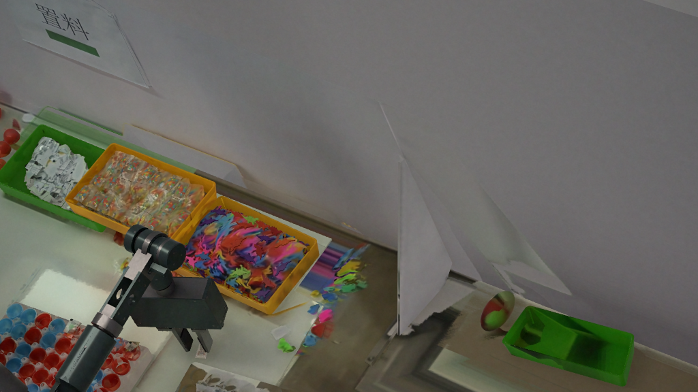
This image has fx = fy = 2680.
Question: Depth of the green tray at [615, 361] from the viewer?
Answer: The camera depth at the green tray at [615, 361] is 13.6 ft.

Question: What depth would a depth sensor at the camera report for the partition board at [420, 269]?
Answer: The z-distance from the camera to the partition board at [420, 269] is 14.0 ft.

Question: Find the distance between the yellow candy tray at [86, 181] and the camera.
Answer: The distance from the camera to the yellow candy tray at [86, 181] comes out to 15.2 ft.

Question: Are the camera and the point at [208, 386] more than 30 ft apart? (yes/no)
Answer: No

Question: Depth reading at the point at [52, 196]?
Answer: Seen from the camera, the point at [52, 196] lies at a depth of 15.4 ft.

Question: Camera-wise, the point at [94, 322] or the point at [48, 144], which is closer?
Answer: Out of the point at [94, 322] and the point at [48, 144], closest to the camera is the point at [94, 322].

